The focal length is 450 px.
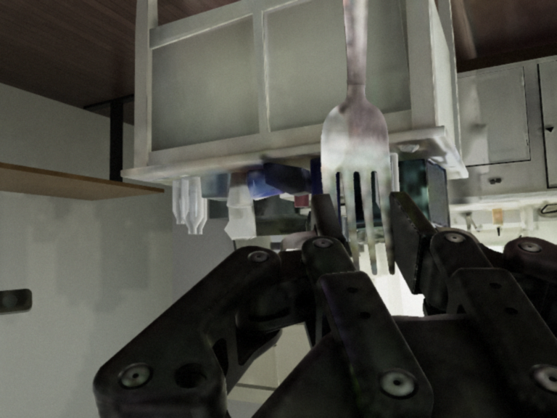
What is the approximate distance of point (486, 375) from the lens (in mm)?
84

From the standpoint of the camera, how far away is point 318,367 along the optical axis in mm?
87

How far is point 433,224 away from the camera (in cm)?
123.9

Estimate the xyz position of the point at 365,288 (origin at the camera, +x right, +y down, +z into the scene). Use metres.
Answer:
(0.019, 0.017, 0.099)

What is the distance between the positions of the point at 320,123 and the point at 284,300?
1155mm

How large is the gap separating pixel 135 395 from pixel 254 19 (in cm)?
140.4

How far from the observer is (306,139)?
1244mm

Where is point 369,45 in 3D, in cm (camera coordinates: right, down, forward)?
(24.0, -43.1, 119.9)

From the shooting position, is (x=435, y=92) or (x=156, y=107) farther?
(x=156, y=107)

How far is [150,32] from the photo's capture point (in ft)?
5.04

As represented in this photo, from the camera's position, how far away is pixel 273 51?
133.1 cm

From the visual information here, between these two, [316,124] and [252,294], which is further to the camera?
[316,124]

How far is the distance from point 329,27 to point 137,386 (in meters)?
1.30

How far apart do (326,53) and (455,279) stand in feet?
4.05

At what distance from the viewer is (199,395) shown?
0.08m

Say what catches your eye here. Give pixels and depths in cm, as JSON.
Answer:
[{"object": "silver fork", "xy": [341, 131], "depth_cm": 17.4}]

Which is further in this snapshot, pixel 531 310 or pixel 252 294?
pixel 252 294

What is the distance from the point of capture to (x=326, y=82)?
4.090 ft
